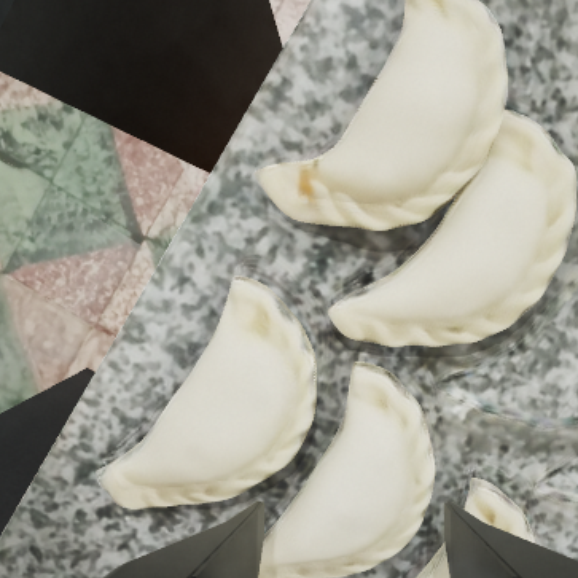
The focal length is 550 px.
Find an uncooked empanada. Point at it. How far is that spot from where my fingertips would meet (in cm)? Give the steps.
Where the fingertips would meet: at (354, 520), depth ~ 18.6 cm
Uncooked empanada: at (480, 242), depth ~ 19.0 cm
Ahead = object depth - fingertip depth = 19.0 - 18.6 = 0.4 cm
Right of the fingertips ~ 4.3 cm
Down from the fingertips ~ -9.4 cm
Distance = sqrt(ahead**2 + right**2 + down**2) = sqrt(0.4**2 + 4.3**2 + (-9.4)**2) = 10.3 cm
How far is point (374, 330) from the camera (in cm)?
20.5
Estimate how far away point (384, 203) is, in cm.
19.4
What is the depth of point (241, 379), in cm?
19.6
